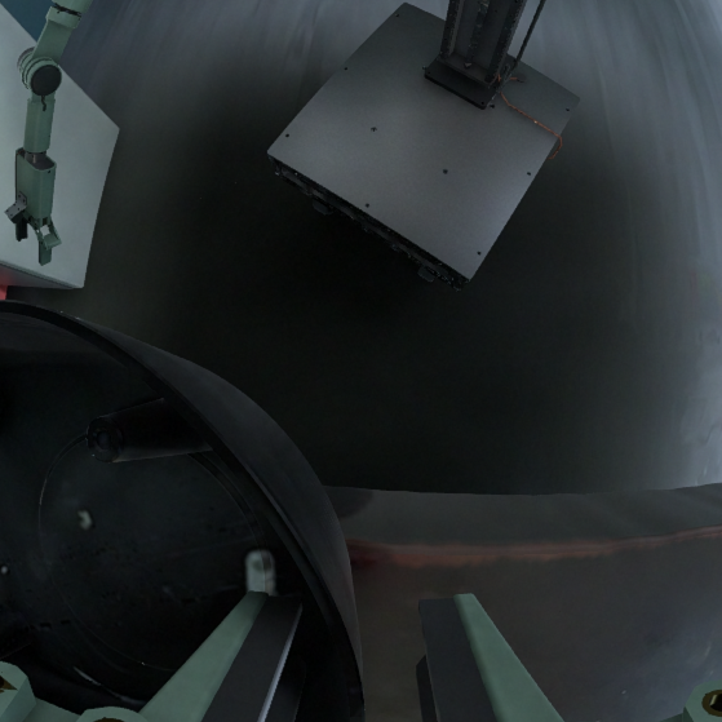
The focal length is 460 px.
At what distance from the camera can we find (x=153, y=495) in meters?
0.128

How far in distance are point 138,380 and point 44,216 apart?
2.332 feet

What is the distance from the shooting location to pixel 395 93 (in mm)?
925

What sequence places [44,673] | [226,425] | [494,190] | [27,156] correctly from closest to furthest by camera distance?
1. [226,425]
2. [44,673]
3. [27,156]
4. [494,190]

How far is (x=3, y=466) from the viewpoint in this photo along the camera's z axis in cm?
13.2

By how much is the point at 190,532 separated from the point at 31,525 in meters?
0.069

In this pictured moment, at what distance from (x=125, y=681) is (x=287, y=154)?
98.7 cm

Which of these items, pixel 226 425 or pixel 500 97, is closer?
pixel 226 425

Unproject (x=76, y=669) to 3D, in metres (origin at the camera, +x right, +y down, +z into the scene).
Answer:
(-0.112, 0.124, 0.128)

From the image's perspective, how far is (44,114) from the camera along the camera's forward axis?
503 mm

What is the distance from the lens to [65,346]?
116mm

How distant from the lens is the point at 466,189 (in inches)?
35.86

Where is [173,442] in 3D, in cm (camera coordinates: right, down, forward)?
(-4.1, 1.8, 9.5)

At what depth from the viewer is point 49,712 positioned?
0.128ft

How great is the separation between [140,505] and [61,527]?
0.037 metres

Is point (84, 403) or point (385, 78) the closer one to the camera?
point (84, 403)

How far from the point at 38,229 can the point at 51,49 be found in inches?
11.80

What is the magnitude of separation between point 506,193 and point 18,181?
95.7cm

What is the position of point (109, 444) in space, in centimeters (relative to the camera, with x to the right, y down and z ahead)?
(-4.9, 1.7, 7.9)

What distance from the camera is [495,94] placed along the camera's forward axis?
91.1 centimetres

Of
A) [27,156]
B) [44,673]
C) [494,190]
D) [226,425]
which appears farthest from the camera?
[494,190]

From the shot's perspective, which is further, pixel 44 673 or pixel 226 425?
pixel 44 673

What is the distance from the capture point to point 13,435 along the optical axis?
0.435 feet
